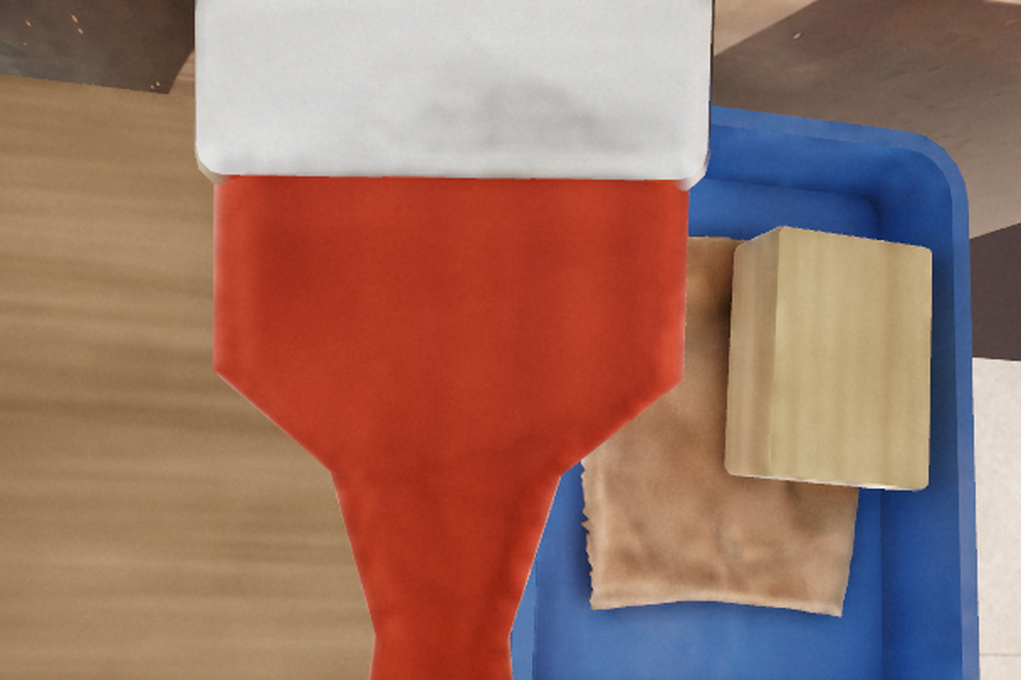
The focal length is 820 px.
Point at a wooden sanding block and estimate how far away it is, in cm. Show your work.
Pixel: (855, 348)
Opposite edges: (825, 483), (837, 233)
Span in the image = sqrt((837 - 825)**2 + (483 - 233)**2) = 250 px
Physical span ~ 8.7 cm
Depth = focal length * physical span / span in the image = 820 * 8.7 / 250 = 28.5 cm
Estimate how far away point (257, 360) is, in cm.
7.9
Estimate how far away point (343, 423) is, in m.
0.079
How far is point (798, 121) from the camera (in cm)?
29.9
